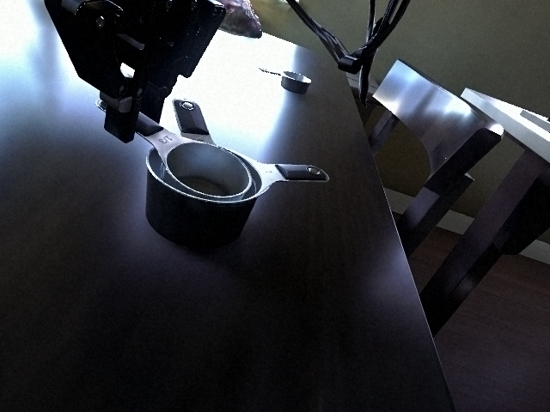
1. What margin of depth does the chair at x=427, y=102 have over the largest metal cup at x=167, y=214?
around 37.8 cm
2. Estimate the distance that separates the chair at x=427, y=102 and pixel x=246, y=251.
around 49.4 cm
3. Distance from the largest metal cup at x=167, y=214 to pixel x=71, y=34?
around 11.6 cm
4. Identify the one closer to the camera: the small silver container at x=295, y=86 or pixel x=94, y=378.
pixel x=94, y=378
